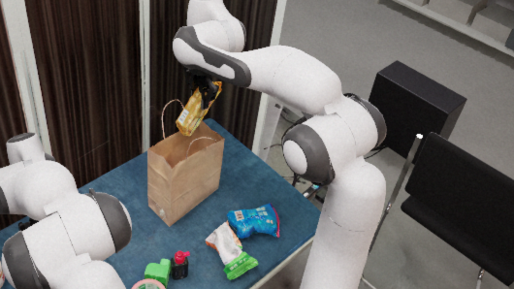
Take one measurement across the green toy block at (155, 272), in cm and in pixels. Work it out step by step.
Physical span ≈ 6.4 cm
Opposite edges: (145, 271), (168, 274)
Apparent span = √((168 − 145)² + (274 − 271)²) = 23 px
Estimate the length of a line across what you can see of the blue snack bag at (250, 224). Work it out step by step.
Physical span ≈ 15.5 cm
Opposite edges: (233, 228), (279, 219)
Apparent span = √((279 − 233)² + (228 − 219)²) = 47 px
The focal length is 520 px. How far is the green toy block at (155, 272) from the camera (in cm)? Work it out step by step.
Distance from the camera = focal length × physical span / apparent span = 520 × 6.4 / 23 = 144.7 cm
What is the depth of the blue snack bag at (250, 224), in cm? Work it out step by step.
Distance from the camera = focal length × physical span / apparent span = 520 × 15.5 / 47 = 171.5 cm
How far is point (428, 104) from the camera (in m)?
2.671
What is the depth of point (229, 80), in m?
1.105
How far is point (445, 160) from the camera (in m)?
1.762
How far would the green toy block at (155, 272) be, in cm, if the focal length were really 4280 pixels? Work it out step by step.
Distance from the camera = focal length × physical span / apparent span = 4280 × 6.4 / 23 = 1191.0 cm
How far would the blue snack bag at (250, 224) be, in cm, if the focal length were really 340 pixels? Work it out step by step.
Distance from the camera = focal length × physical span / apparent span = 340 × 15.5 / 47 = 112.1 cm
